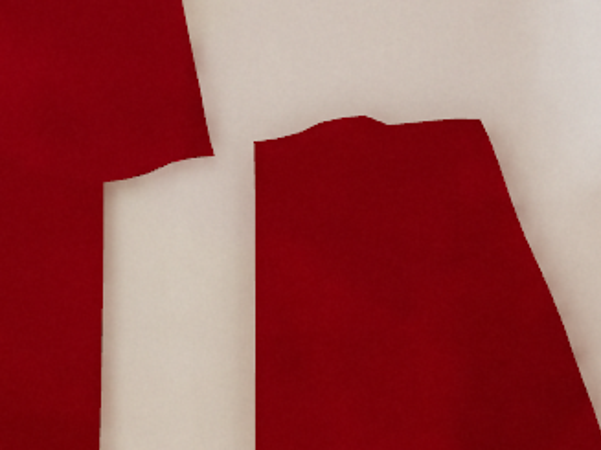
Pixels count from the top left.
The surface at (464, 326) to the surface at (287, 320), how far?
a) 0.027 meters b) 0.046 meters c) 0.010 meters d) 0.016 meters
Answer:
a
Determine the distance from the surface at (122, 107) to the surface at (315, 241).
a) 0.038 meters b) 0.018 meters
Answer:
a
What is the distance between the camera and the surface at (122, 107)?
a) 0.313 meters b) 0.184 meters
Answer:
b
How far are the surface at (56, 370) and the surface at (506, 436) from each other?
a) 0.021 meters b) 0.039 meters c) 0.128 meters d) 0.070 meters
Answer:
d
